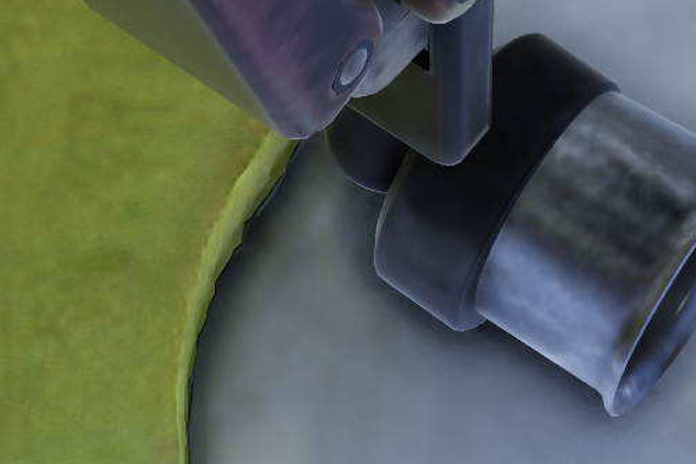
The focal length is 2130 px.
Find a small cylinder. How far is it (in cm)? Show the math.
Location: (582, 280)
Edge pixels: (455, 330), (600, 71)
Size in pixels = sqrt((600 - 455)^2 + (330 - 71)^2) = 297 px
Real size: about 4.2 cm
Depth = focal length * real size / size in pixels = 2130 * 4.2 / 297 = 30.1 cm
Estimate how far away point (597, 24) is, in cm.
34.4
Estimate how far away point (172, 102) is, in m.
0.306
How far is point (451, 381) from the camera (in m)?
0.314
